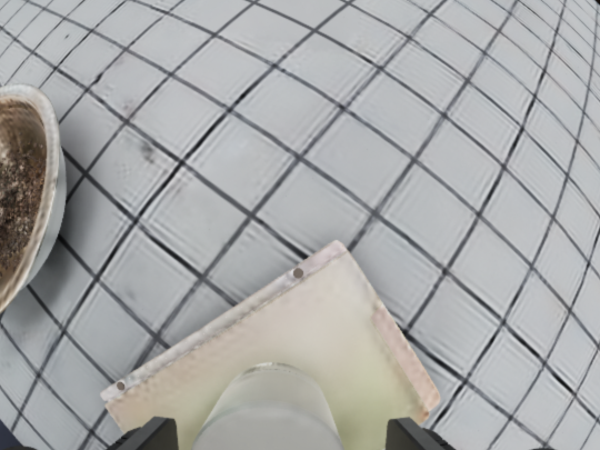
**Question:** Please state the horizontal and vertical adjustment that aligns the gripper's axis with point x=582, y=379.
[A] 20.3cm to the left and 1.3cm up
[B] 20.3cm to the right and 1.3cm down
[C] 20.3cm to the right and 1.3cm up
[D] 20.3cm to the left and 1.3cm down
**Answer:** [B] 20.3cm to the right and 1.3cm down

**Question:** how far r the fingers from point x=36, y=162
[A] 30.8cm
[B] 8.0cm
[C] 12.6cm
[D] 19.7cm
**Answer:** [D] 19.7cm

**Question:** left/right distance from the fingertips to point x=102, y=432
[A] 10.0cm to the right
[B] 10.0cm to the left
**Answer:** [B] 10.0cm to the left

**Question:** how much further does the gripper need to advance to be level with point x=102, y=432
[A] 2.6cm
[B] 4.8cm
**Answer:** [B] 4.8cm

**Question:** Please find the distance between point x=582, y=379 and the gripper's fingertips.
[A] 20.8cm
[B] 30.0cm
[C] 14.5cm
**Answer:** [A] 20.8cm

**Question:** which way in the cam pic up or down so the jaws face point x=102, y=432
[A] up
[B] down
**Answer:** [B] down

